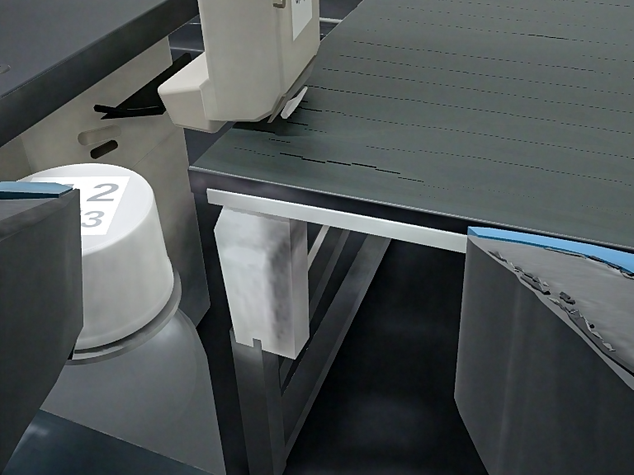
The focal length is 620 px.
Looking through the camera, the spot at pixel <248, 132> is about 7.4 inches away.
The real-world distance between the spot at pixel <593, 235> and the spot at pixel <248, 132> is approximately 4.0 inches.
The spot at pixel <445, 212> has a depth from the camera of 6.0 inches.
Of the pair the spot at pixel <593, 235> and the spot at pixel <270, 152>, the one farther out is the spot at pixel <270, 152>.
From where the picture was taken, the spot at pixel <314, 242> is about 11.4 inches away.
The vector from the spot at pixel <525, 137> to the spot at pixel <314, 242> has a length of 5.0 inches.
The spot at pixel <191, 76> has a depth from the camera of 7.6 inches.
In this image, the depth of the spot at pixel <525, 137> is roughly 7.2 inches.
